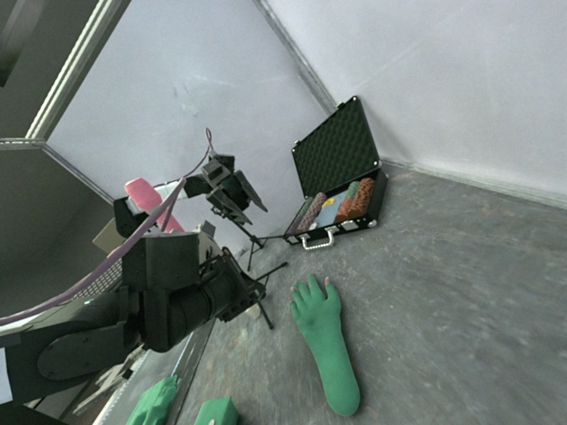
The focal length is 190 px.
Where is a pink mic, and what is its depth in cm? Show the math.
Location: (146, 198)
Edges: (135, 202), (151, 186)
Size in the image = √((151 - 135)² + (202 - 186)²) = 23 px
Actual size ≈ 4.6 cm
Distance from the camera = focal length · actual size / size in the image = 190 · 4.6 / 23 = 38.0 cm
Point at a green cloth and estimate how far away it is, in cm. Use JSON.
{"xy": [149, 413], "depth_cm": 41.2}
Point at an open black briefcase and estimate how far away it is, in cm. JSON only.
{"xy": [330, 144], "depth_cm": 62.8}
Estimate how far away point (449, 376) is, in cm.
18.2
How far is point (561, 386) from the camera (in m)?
0.141
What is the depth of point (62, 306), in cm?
19.6
